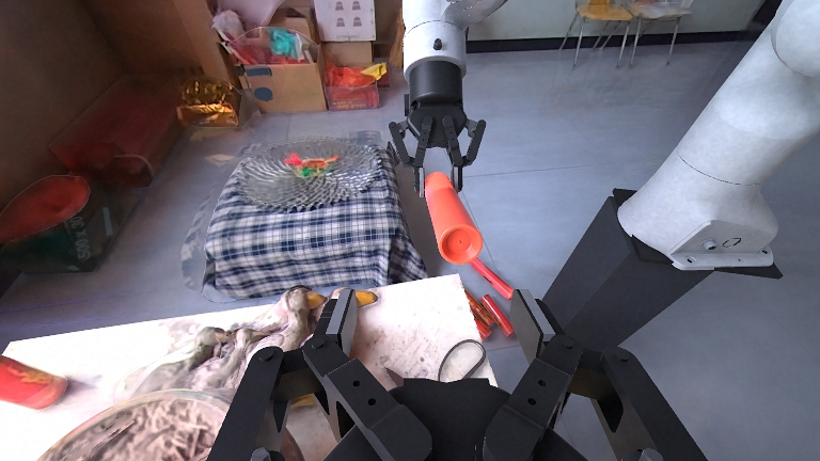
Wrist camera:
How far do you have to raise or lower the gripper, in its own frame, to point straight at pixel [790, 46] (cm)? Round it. Up: 15 cm
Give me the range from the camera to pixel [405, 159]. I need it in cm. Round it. About 43 cm
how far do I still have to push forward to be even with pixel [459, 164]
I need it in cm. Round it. About 28 cm
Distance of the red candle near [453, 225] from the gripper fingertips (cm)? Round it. About 10 cm
